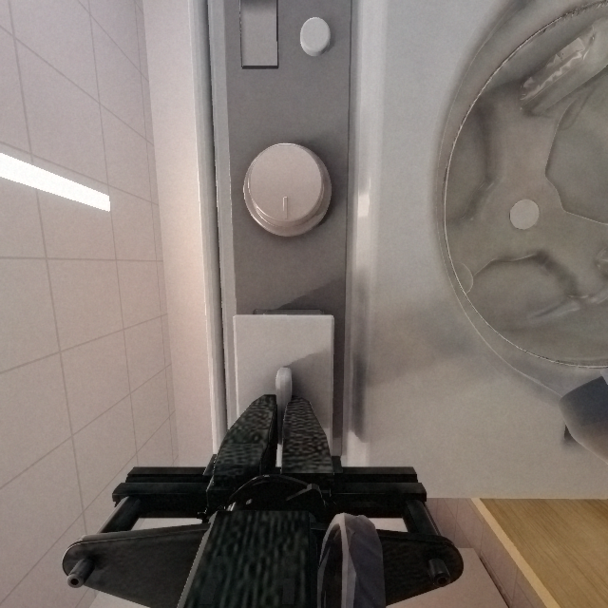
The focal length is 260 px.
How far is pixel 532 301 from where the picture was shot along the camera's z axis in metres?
0.27

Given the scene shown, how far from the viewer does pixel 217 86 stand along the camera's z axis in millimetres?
148

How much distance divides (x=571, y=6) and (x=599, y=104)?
129 millimetres

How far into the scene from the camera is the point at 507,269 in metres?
0.26

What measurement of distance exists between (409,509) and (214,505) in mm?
60

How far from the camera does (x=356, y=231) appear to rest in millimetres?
157

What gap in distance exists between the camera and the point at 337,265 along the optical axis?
0.520ft

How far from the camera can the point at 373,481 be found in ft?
0.29

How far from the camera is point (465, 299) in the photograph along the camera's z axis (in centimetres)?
17.6

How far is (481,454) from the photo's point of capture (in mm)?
160

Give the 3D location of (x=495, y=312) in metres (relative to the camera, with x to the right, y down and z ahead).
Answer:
(0.195, 0.008, 0.267)

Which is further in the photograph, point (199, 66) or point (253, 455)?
point (199, 66)

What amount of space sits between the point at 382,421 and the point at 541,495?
0.369ft

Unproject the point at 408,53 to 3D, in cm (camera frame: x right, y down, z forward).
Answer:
(5.1, -12.3, 12.9)

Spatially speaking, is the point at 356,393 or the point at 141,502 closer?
the point at 141,502

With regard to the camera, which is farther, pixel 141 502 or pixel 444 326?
pixel 444 326

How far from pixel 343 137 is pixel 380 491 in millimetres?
167
